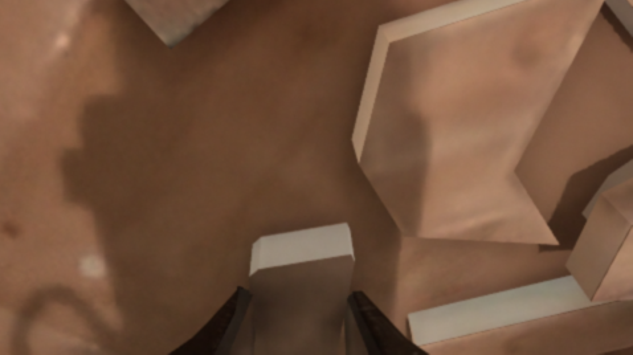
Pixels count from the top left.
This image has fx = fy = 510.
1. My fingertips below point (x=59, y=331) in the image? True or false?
False.
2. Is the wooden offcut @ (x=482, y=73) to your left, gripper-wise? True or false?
False.
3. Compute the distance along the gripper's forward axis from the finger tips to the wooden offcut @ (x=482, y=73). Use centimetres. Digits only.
1.3
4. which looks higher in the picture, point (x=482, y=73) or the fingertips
Point (x=482, y=73).
